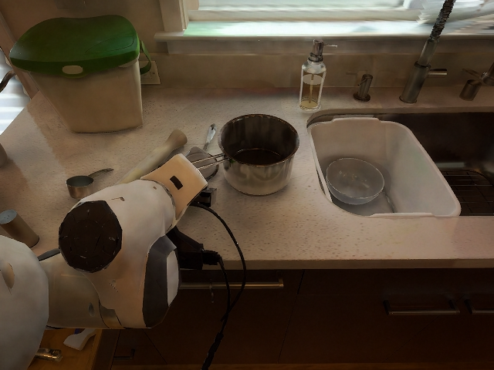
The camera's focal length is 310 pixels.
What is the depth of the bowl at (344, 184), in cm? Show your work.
Physical size ≈ 17.3 cm
Edge pixels: (326, 181), (384, 181)
Apparent size = 384 - 326 = 58 px
Distance from the camera = focal length * physical size / apparent size = 310 * 17.3 / 58 = 92.5 cm
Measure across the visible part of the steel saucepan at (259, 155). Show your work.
Physical size ≈ 17.9 cm
Edge pixels: (218, 132), (291, 173)
Apparent size = sqrt((291 - 218)^2 + (173 - 132)^2) = 84 px
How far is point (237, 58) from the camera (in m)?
0.930
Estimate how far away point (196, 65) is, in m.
0.945
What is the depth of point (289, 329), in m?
0.903
